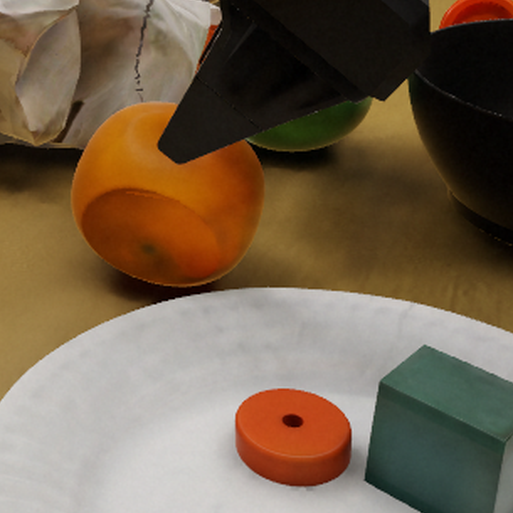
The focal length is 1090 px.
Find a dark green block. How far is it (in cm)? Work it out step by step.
Pixel: (481, 429)
Edges: (420, 511), (484, 370)
Apparent span = √((484 - 420)² + (511 - 370)²) = 155 px
Physical span ≈ 4.6 cm
Depth = focal length × physical span / apparent span = 1090 × 4.6 / 155 = 32.3 cm
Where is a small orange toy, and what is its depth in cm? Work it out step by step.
Pixel: (293, 448)
Edges: (235, 438), (351, 438)
Apparent span = 351 - 235 = 116 px
Physical span ≈ 3.6 cm
Depth = focal length × physical span / apparent span = 1090 × 3.6 / 116 = 33.8 cm
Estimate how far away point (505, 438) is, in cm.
29.6
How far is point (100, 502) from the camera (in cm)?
32.5
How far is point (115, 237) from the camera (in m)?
0.419
